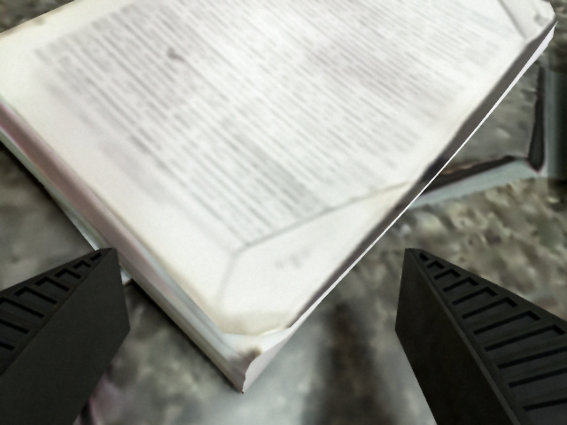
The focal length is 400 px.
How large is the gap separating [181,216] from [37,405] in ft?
0.18

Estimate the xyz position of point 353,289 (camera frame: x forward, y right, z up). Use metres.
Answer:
(0.151, 0.027, -0.029)

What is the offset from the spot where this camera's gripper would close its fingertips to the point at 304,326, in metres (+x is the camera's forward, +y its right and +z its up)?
(0.020, 0.014, -0.023)

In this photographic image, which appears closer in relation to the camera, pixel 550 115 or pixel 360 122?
pixel 360 122

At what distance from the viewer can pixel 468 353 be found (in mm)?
72

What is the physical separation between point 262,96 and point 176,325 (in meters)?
0.09

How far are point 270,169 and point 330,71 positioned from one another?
0.05 m

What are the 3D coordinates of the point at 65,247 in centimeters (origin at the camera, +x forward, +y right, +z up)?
(14.3, -7.9, -1.3)

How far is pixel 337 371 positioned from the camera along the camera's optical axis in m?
0.14

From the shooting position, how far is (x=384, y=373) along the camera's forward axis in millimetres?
139

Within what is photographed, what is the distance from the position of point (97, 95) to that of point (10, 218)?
0.193ft

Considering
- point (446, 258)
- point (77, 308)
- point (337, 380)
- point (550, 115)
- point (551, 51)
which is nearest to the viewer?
point (77, 308)

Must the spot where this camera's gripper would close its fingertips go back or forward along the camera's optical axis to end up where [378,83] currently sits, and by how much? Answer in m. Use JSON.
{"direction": "forward", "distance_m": 0.033}

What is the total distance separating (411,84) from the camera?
15.6 cm

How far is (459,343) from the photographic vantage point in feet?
0.25

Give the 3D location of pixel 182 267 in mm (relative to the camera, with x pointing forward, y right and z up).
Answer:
(106, -27, -15)

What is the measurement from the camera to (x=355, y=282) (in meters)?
0.15

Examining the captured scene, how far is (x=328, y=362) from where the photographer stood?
0.453 feet

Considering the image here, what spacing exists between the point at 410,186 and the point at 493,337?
0.07 meters

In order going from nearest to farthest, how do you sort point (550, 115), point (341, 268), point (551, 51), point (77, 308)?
point (77, 308) → point (341, 268) → point (550, 115) → point (551, 51)

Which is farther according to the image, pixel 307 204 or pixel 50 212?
pixel 50 212

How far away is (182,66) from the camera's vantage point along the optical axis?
141 millimetres

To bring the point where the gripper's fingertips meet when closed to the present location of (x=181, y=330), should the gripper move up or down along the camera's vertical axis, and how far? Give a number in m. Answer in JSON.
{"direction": "down", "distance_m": 0.022}

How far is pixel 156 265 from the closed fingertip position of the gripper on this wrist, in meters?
0.03

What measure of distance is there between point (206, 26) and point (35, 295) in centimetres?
11.3

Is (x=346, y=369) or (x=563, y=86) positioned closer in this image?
(x=346, y=369)

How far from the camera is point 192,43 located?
5.78 inches
